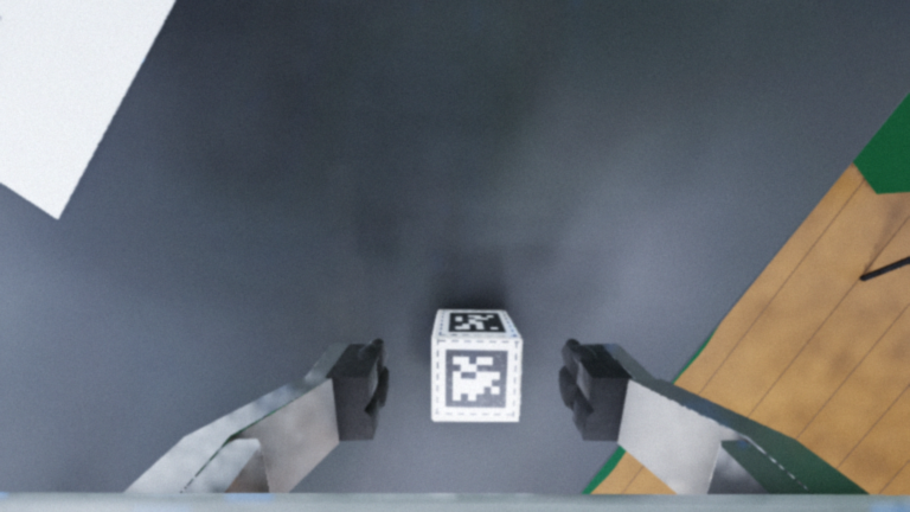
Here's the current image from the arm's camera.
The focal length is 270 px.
Determine whether the gripper is lined up with point 589,480 to a tolerance of 50 mm. Return a boolean.

False

Determine whether the gripper is lined up with point 407,177 to a tolerance of 40 mm. Return a boolean.

False

on the wrist cam picture how far up or down is point 543,395 from where the fingers aim
I need it in mm. Use signs: + is up.

-39

How far off are the gripper fingertips from the white marker cube in mm?

6

how far forward must the claw go to be level with point 589,480
I need it in mm.

28

Please report the left/right offset of point 543,395 from the gripper. I need it in mm. Use signs: + is right.

+34

